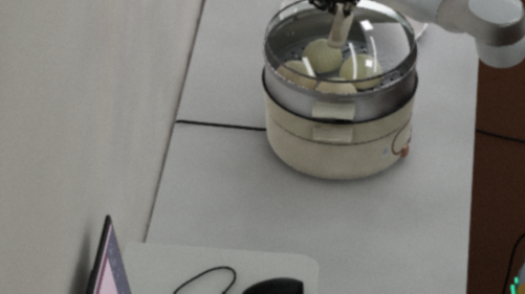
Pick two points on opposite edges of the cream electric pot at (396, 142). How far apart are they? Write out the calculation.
Real size ≈ 26.8 cm
Opposite edges: (270, 143), (408, 147)
Size in pixels = √((408 − 270)² + (147 − 143)²) = 138 px
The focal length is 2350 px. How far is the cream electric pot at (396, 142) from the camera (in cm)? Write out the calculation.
Distance = focal length × real size ÷ size in pixels = 2350 × 26.8 ÷ 138 = 456.4 cm
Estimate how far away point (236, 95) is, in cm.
476.2
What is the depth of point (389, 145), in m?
4.510
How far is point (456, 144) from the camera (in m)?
4.616
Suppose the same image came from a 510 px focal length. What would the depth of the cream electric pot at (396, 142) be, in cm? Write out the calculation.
Distance = focal length × real size ÷ size in pixels = 510 × 26.8 ÷ 138 = 99.0 cm
